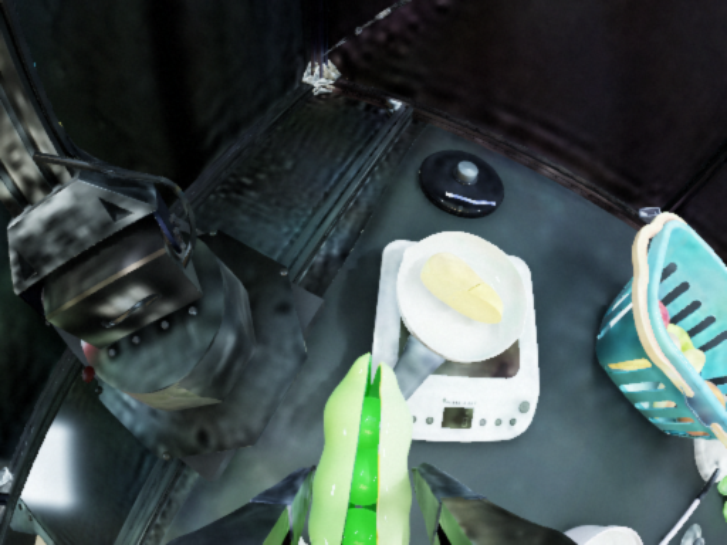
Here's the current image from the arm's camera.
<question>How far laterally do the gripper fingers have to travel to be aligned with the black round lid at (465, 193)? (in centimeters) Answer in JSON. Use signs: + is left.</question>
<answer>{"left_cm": -12.1}</answer>
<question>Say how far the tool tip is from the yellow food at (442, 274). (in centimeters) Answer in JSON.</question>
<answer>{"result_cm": 18.4}</answer>
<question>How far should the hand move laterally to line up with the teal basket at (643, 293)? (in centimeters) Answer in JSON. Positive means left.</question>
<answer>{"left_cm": -23.0}</answer>
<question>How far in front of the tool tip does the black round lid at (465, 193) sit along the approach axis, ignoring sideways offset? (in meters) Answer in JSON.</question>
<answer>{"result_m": 0.311}</answer>
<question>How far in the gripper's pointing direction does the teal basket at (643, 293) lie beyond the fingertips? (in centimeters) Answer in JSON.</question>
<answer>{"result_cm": 11.6}</answer>
